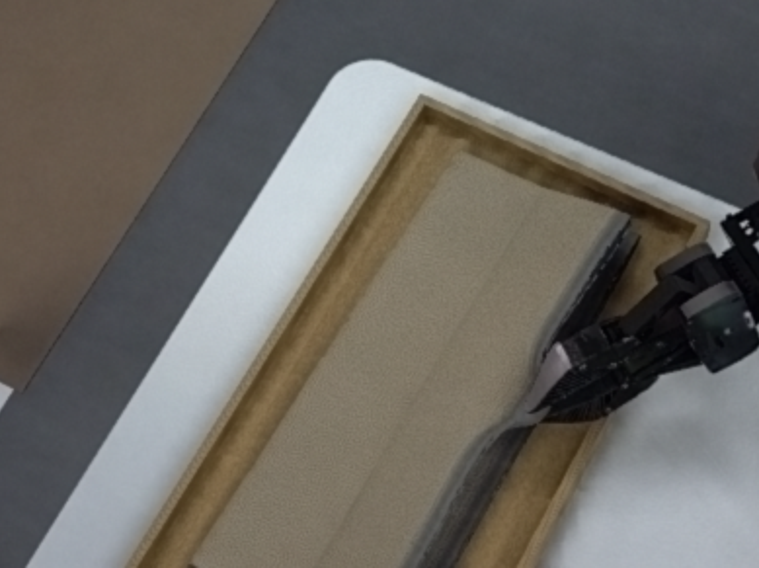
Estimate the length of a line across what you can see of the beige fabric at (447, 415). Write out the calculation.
Real size ≈ 16.8 cm
Endpoints: (332, 341), (514, 459)
Size in pixels = √((514 - 332)² + (459 - 341)²) = 217 px
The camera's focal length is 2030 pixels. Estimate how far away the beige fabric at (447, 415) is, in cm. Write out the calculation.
Depth = focal length · real size / size in pixels = 2030 · 16.8 / 217 = 157.2 cm
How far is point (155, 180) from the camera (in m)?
2.545
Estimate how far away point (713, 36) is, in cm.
262.2
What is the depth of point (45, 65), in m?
2.637
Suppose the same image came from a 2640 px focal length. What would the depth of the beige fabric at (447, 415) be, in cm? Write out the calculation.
Depth = focal length · real size / size in pixels = 2640 · 16.8 / 217 = 204.4 cm
